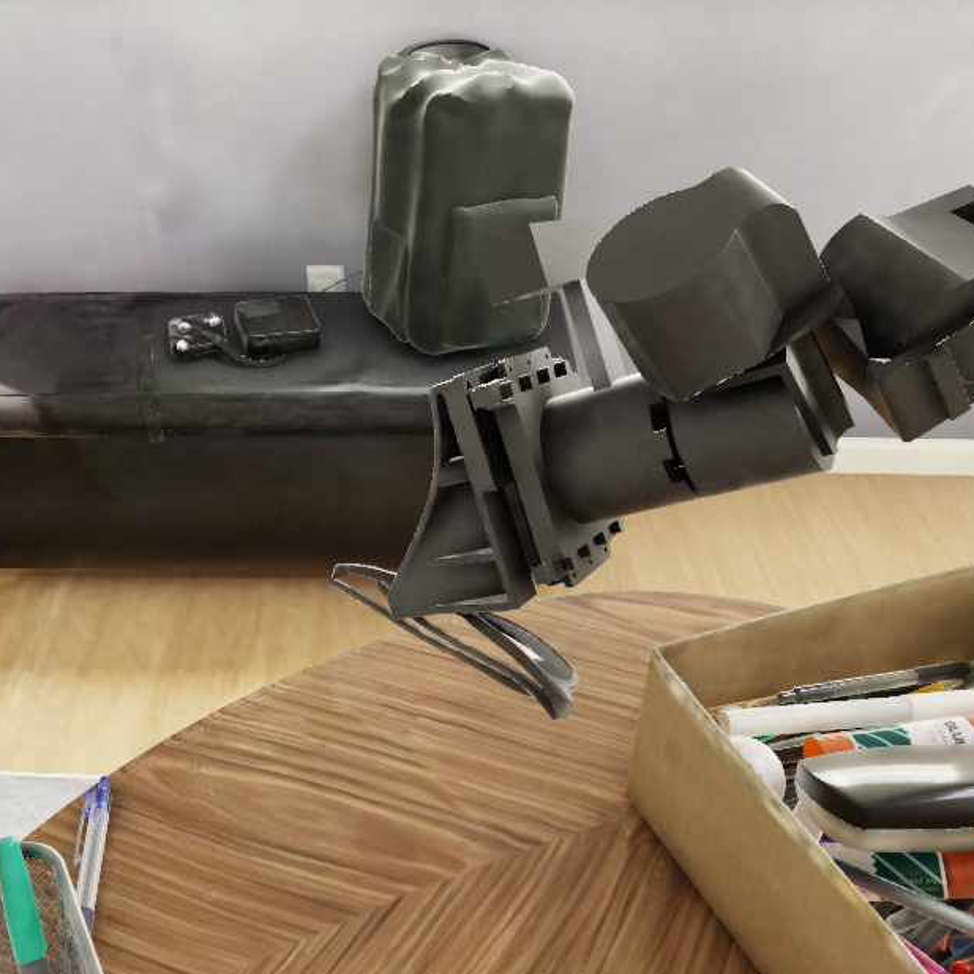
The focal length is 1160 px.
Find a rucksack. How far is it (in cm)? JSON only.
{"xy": [431, 169], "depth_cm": 190.7}
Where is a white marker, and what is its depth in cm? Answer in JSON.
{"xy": [875, 709], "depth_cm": 59.6}
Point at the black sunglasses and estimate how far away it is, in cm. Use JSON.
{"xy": [550, 698], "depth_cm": 49.5}
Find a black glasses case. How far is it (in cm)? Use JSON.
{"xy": [897, 802], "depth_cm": 50.3}
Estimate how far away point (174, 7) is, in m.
2.067
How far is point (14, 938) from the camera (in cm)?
45.6
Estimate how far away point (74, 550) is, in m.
2.247
